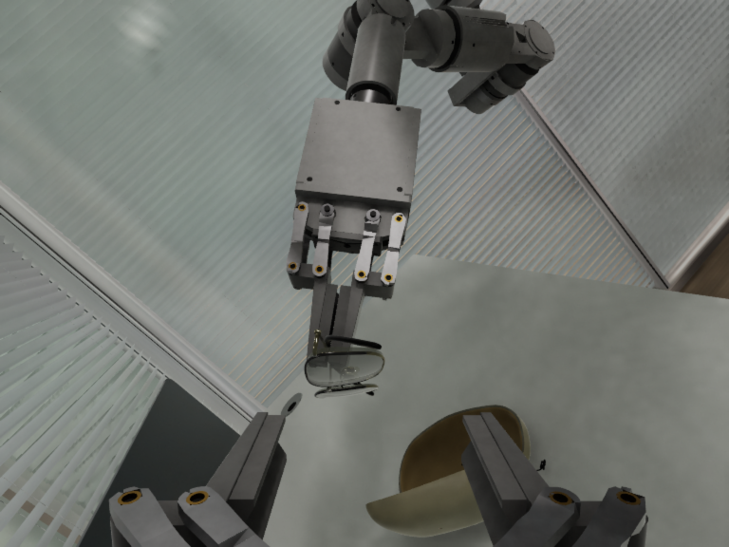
Is the camera closer to point (338, 39) than to the thin metal framed glasses at (361, 367)?

no

What is the depth value of point (146, 463), in inches? Reply in plain English.

The scene depth at point (146, 463) is 23.6 inches.

What's the z-distance of point (402, 507) from the camera, in inches? Reply in plain English.

In camera coordinates, point (402, 507) has a depth of 16.4 inches.

Point (501, 456) vs point (169, 513): is the first one farther from the camera?

yes

I want to know how far point (391, 139) is from the camera. Report lengths in inches. Reply in plain English.

In camera coordinates, point (391, 139) has a depth of 14.3 inches.

In this picture, how far from the camera is point (500, 94), in inches? Reply in plain English.

Along the camera's viewing axis, point (500, 94) is 27.4 inches out.

Give the 3D distance separating the thin metal framed glasses at (361, 367) and point (146, 463). Report lengths in inches. Reply in plain English.

The actual distance between the thin metal framed glasses at (361, 367) and point (146, 463) is close to 19.0 inches.

How far do you reckon point (391, 139) is from point (169, 513), in inches? Reply in plain English.

The real-world distance between point (391, 139) and point (169, 513) is approximately 11.9 inches.

